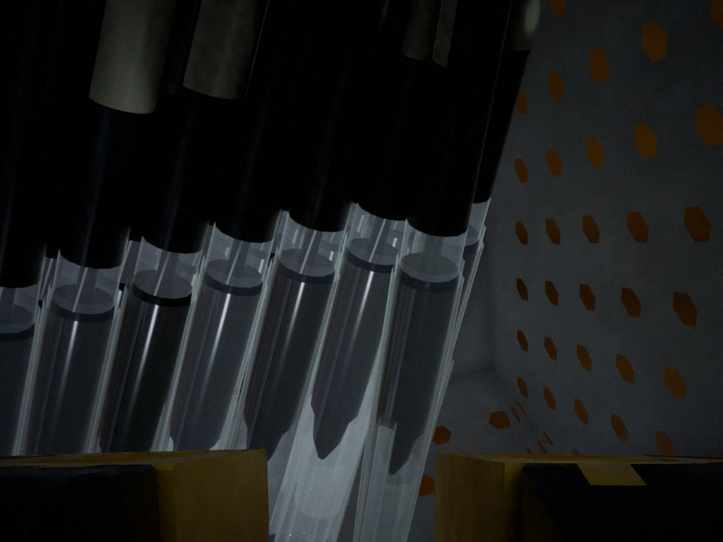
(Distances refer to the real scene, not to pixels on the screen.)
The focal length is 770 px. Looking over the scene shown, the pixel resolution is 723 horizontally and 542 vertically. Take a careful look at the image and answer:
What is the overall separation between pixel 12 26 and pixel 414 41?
54 mm

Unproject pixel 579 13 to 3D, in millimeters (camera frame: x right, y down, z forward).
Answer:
(32, -38, 115)

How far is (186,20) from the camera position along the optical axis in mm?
112

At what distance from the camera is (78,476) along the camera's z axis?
0.040 metres

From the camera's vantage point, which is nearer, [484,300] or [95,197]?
[95,197]

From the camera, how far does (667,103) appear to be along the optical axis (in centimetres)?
10.1

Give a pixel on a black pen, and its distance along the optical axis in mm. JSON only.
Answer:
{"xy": [460, 97], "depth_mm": 106}

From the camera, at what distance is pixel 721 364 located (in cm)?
10.6

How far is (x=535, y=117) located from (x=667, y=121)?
0.123 feet

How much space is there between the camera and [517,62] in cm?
11.3

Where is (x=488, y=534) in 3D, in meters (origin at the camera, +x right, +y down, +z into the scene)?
(0.009, 0.020, 0.058)

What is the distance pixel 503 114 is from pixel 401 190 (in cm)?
1.9

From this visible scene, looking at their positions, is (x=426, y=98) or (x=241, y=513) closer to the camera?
(x=241, y=513)

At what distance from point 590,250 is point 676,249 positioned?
2.4 centimetres

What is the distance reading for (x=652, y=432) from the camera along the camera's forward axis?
129mm

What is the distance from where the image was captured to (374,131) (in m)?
0.125

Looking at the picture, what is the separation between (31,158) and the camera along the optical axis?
10.9cm

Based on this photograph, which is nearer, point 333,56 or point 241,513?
point 241,513
